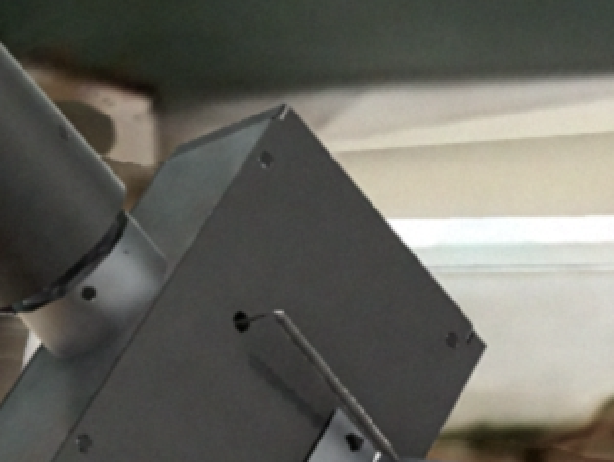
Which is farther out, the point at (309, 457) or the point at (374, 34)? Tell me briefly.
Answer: Farther: the point at (374, 34)
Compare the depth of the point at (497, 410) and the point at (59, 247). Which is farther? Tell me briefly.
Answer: Farther: the point at (497, 410)
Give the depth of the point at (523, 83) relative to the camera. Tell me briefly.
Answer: About 110.2 cm from the camera.
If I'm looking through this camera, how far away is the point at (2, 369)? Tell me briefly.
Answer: Approximately 107.0 cm.
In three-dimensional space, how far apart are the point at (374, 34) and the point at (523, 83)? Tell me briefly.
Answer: About 5.2 cm.
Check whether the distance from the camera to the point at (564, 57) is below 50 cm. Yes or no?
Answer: no
